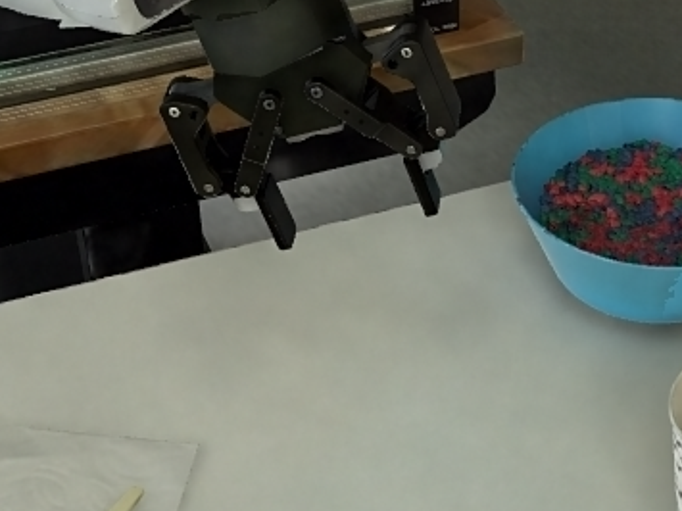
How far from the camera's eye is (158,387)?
97.7cm

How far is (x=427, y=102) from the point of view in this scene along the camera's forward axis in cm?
85.0

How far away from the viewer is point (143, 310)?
1.032 meters

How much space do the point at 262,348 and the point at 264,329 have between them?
0.057ft

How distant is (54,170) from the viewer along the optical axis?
1252mm

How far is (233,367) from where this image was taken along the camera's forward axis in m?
0.987

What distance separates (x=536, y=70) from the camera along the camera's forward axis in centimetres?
267.1

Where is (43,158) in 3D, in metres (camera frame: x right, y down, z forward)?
(-0.210, -0.068, 1.231)

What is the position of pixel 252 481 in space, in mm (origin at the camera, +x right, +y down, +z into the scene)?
(-47, 119, 913)

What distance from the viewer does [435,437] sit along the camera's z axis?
932 millimetres

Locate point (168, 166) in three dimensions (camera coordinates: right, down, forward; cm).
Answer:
(-12.7, -6.6, 128.3)

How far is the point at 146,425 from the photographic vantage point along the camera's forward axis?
952 millimetres

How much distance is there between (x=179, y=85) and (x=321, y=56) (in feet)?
0.270

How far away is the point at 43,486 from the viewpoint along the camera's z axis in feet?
3.003

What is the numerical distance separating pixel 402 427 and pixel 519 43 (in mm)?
471

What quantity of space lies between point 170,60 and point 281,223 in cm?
36.7

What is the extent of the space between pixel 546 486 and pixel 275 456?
0.147 meters

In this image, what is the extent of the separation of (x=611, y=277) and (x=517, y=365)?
7.5 cm
